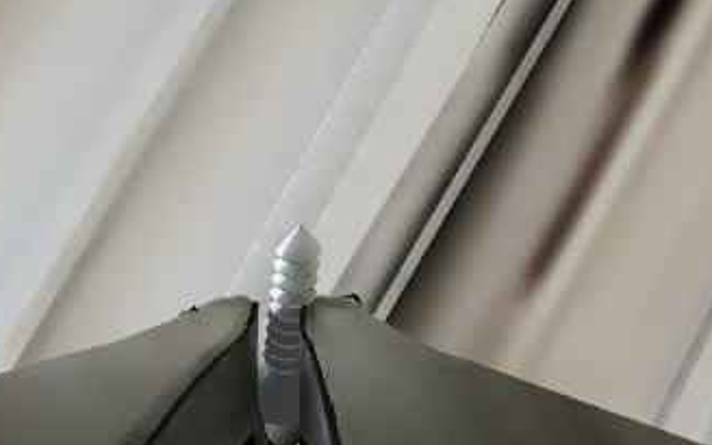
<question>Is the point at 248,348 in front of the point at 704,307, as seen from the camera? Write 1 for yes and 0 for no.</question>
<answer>1</answer>
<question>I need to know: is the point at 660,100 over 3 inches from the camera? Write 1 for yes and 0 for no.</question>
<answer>1</answer>
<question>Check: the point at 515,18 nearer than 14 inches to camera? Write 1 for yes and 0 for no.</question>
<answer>1</answer>
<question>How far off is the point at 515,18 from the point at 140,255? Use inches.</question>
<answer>~2.3 inches</answer>
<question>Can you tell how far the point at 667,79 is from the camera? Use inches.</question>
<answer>~6.5 inches</answer>
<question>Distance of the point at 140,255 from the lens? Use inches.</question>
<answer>~6.3 inches</answer>
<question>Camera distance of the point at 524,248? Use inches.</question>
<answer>~6.2 inches</answer>
